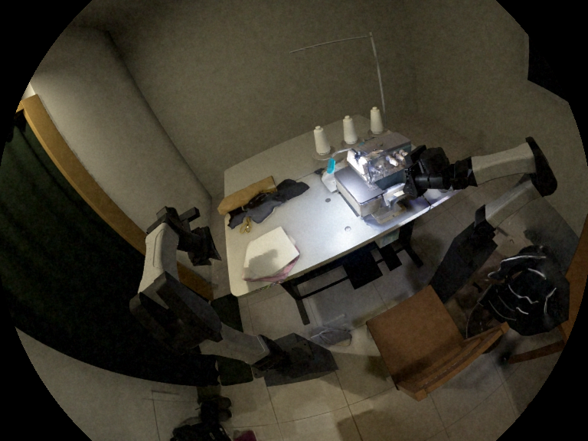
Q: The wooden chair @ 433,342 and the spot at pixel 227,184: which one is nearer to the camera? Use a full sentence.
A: Checking the wooden chair @ 433,342 against the spot at pixel 227,184, the one with less depth is the wooden chair @ 433,342.
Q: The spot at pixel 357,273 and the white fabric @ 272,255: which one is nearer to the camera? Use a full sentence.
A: Checking the spot at pixel 357,273 against the white fabric @ 272,255, the one with less depth is the white fabric @ 272,255.
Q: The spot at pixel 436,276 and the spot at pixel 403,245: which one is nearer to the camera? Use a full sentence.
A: Checking the spot at pixel 436,276 against the spot at pixel 403,245, the one with less depth is the spot at pixel 436,276.
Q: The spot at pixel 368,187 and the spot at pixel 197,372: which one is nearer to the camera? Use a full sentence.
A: Checking the spot at pixel 368,187 against the spot at pixel 197,372, the one with less depth is the spot at pixel 368,187.
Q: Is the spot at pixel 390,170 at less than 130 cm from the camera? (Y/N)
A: Y
